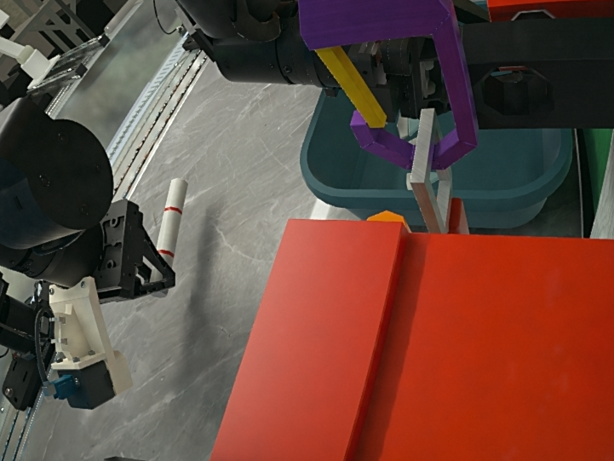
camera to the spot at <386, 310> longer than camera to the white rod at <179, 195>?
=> No.
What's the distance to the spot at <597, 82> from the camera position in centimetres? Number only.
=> 10.6
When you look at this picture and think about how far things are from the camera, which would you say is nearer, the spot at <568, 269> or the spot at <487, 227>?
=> spot at <568, 269>
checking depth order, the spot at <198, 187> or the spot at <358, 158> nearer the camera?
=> spot at <358, 158>
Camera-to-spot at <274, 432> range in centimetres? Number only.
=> 7.2
